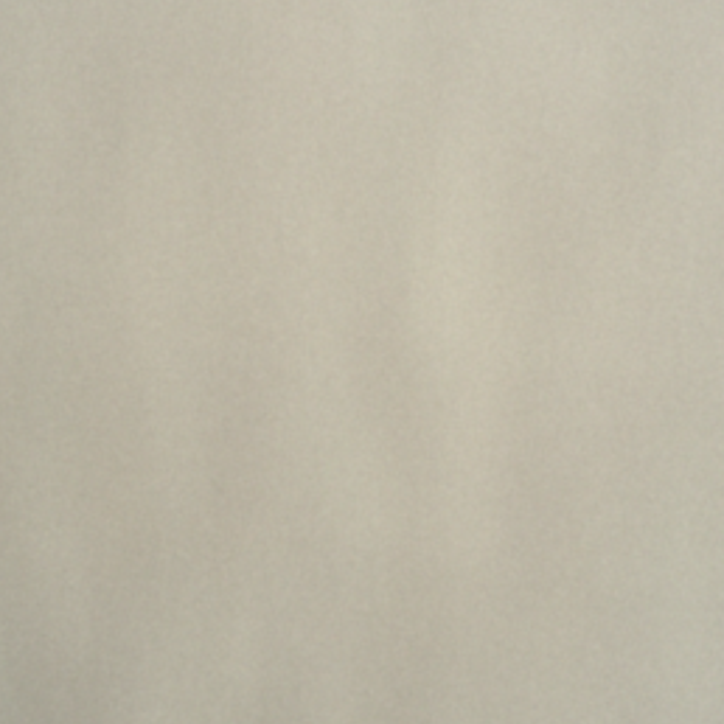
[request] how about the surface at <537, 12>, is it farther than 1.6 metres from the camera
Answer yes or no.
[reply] Yes.
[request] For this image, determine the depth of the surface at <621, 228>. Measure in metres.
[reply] 2.12 metres.
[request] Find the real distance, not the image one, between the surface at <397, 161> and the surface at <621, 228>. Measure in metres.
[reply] 0.14 metres.
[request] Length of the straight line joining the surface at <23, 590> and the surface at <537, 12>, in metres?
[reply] 0.58 metres.
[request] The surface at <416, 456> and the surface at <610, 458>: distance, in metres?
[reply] 0.13 metres.
